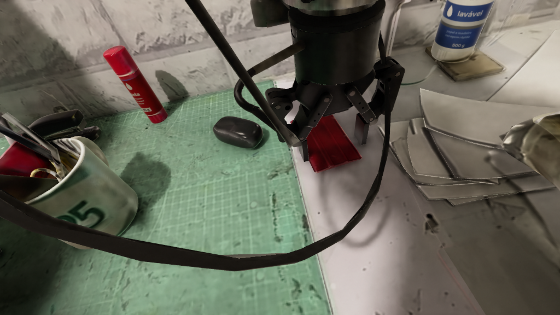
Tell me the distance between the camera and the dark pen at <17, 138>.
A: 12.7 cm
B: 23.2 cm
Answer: B: 23.2 cm
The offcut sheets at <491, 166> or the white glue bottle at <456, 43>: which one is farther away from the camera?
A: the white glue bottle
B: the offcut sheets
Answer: A: the white glue bottle
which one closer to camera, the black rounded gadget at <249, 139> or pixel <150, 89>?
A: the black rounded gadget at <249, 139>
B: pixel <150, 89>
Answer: A: the black rounded gadget at <249, 139>
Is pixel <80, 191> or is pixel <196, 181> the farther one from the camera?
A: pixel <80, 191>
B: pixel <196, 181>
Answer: B: pixel <196, 181>
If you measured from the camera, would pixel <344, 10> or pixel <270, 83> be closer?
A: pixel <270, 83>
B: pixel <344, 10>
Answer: B: pixel <344, 10>
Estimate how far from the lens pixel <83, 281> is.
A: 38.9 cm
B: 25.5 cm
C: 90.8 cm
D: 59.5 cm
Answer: B: 25.5 cm
